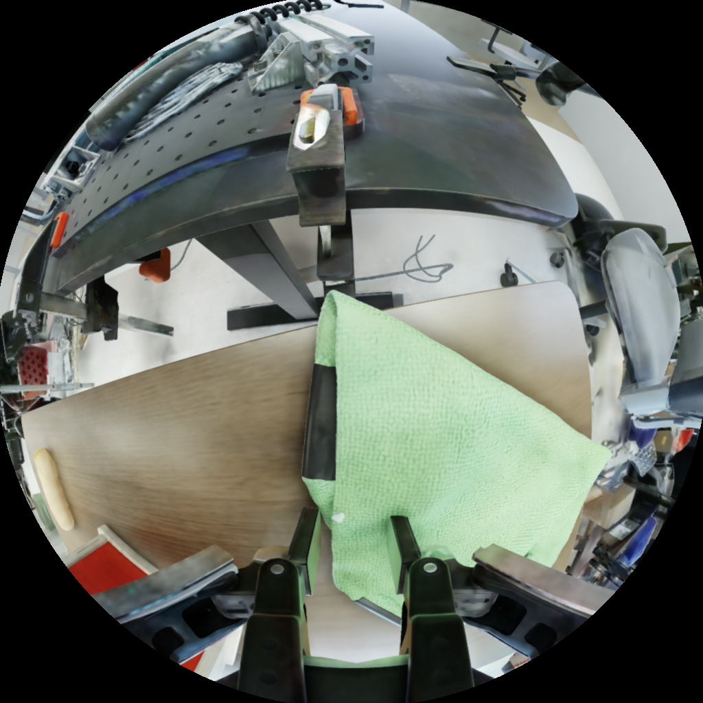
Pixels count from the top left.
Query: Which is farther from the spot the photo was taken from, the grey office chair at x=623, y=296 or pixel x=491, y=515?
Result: the grey office chair at x=623, y=296
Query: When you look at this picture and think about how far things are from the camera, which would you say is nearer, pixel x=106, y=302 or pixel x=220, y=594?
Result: pixel x=220, y=594
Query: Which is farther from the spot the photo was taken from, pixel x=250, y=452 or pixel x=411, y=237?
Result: pixel x=411, y=237
